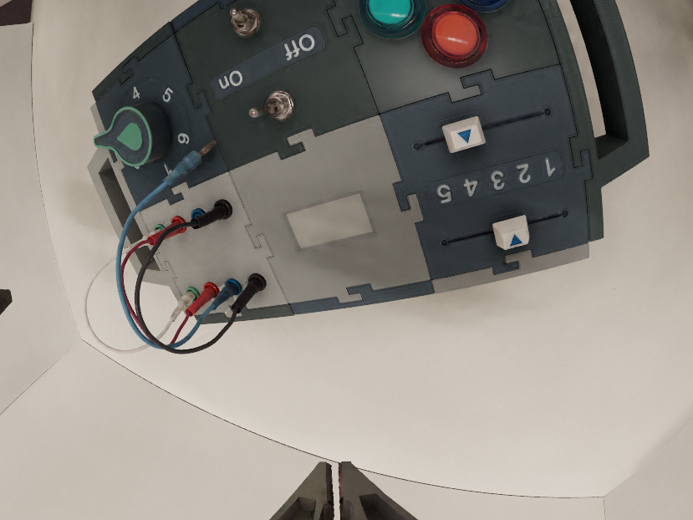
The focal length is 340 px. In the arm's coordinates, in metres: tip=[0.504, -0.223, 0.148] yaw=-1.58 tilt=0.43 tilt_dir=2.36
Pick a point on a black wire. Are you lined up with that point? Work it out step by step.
Black wire: at (164, 346)
Spot straight below the gripper: (393, 267)
Offset right in the picture ~ -0.106 m
Offset up in the picture ~ -0.022 m
Picture right, in the arm's axes = (cos(yaw), sin(yaw)) = (cos(-1.58), sin(-1.58)) = (-0.009, -1.000)
Picture up, in the arm's axes = (-sin(yaw), cos(yaw)) = (1.000, -0.009)
Move = offset right * picture right + offset up * picture up = -0.106 * (-0.009, -1.000) + (-0.022) * (1.000, -0.009) = (-0.021, 0.106) m
Goal = tip + move = (0.504, -0.223) + (-0.021, 0.106) = (0.483, -0.117) m
Length of the move = sqrt((-0.021)**2 + 0.106**2) = 0.108 m
Lined up (within 0.02 m)? 0.108 >= 0.02, so no
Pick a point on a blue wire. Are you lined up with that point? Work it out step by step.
Blue wire: at (149, 197)
Spot straight below the gripper: (393, 267)
Offset right in the picture ~ -0.134 m
Offset up in the picture ~ 0.045 m
Picture right, in the arm's axes = (cos(yaw), sin(yaw)) = (cos(-1.58), sin(-1.58)) = (-0.009, -1.000)
Picture up, in the arm's axes = (-sin(yaw), cos(yaw)) = (1.000, -0.009)
Move = offset right * picture right + offset up * picture up = -0.134 * (-0.009, -1.000) + 0.045 * (1.000, -0.009) = (0.046, 0.134) m
Goal = tip + move = (0.504, -0.223) + (0.046, 0.134) = (0.550, -0.089) m
Length of the move = sqrt(0.046**2 + 0.134**2) = 0.142 m
Lined up (within 0.02 m)? 0.142 >= 0.02, so no
